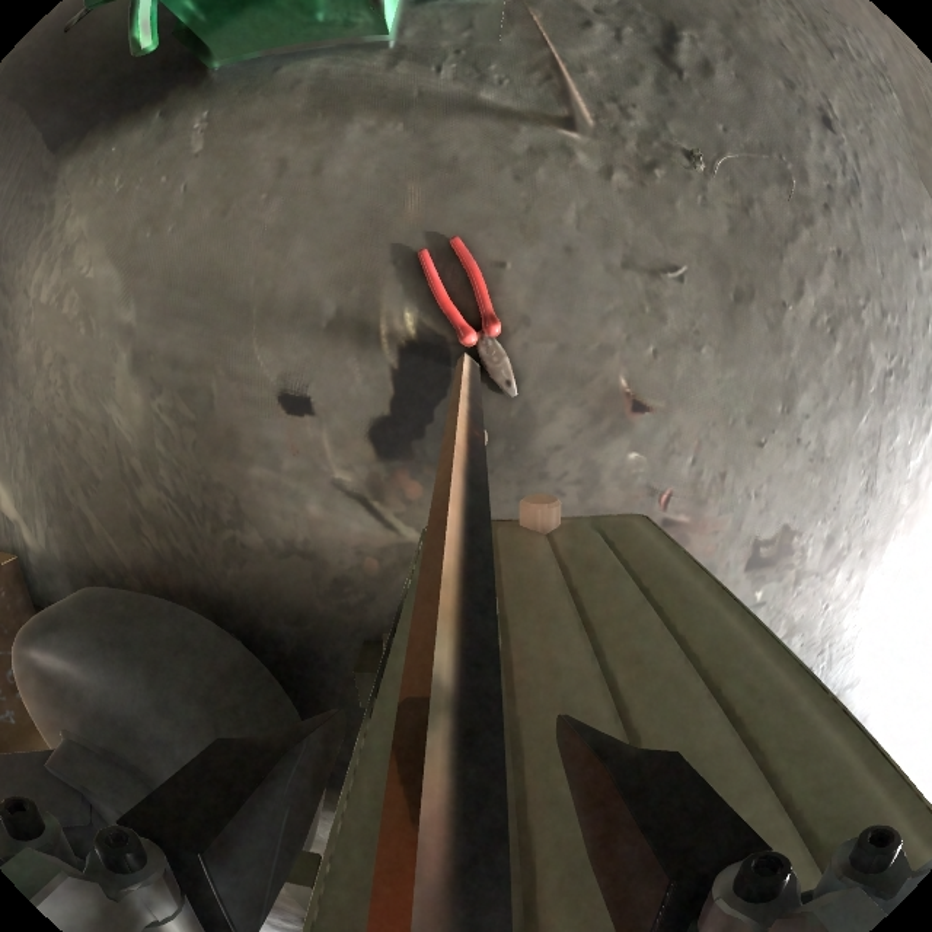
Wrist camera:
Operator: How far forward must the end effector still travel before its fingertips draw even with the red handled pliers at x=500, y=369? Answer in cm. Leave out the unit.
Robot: 36.6
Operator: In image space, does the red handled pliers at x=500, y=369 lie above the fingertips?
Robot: Yes.
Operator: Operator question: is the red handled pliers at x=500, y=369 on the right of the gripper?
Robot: Yes.
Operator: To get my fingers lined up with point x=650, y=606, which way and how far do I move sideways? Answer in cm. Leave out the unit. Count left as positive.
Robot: -10.6
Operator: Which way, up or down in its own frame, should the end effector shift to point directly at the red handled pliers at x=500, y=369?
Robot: up
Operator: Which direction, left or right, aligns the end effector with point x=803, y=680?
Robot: right
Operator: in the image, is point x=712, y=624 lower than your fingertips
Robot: No.
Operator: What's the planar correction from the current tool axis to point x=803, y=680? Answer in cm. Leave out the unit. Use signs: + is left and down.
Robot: (-15.3, 3.1)
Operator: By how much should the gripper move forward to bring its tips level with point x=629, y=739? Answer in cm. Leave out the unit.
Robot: 4.7
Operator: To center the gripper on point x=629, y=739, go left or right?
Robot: right
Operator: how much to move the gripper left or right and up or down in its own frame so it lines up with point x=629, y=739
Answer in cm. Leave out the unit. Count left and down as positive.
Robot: (-6.3, 3.6)
